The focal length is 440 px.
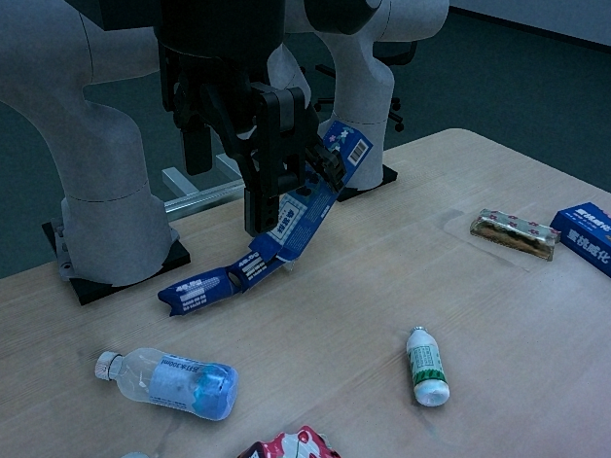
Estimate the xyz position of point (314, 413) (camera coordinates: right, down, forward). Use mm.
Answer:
(11, 222, 528)

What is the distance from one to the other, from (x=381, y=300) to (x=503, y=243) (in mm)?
297

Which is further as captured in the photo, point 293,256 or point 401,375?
point 293,256

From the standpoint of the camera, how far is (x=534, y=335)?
25.66 inches

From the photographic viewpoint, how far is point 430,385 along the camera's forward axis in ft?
1.722

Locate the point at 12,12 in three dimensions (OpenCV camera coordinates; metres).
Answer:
(-0.283, -0.209, 0.423)

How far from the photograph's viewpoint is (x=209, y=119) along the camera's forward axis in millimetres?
283

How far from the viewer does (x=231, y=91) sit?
0.249 meters

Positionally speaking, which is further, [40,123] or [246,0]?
[40,123]

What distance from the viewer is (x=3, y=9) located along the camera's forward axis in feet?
1.378

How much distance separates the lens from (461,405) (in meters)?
0.552

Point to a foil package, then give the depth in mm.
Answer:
(506, 229), 805 mm

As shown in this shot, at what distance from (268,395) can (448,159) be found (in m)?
0.772

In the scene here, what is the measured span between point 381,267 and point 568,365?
0.299 meters

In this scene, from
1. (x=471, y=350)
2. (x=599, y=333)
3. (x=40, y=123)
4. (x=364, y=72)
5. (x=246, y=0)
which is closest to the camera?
(x=246, y=0)

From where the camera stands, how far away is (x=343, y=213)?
34.20 inches

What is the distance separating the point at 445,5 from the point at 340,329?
1.869ft

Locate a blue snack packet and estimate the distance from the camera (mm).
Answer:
(251, 264), 663 mm

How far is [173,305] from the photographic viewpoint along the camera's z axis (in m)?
0.622

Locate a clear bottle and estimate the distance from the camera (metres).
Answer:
(151,370), 0.493 metres
